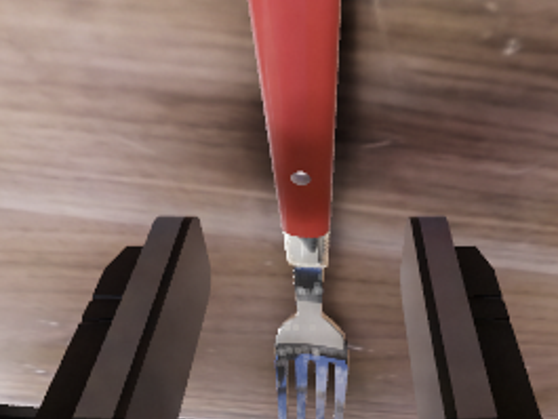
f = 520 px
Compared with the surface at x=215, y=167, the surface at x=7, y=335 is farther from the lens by 60 mm.
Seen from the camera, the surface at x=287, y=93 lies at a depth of 95 mm.
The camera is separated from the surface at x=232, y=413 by 216 mm.
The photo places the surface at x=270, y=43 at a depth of 88 mm.
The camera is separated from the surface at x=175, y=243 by 92 mm.
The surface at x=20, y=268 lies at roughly 161 mm from the camera.
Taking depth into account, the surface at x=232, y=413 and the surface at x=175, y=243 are 143 mm apart.
